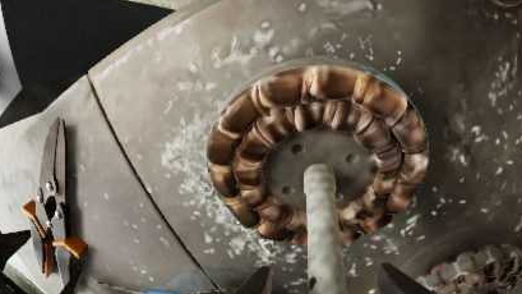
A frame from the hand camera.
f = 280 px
Distance from the fingertips to the copper wound stator at pixel <361, 162>: 7.1 centimetres.
The side of the gripper that the point at <178, 255> is on is the left.
The approach depth from the fingertips to the point at <178, 255> is about 10.3 centimetres.
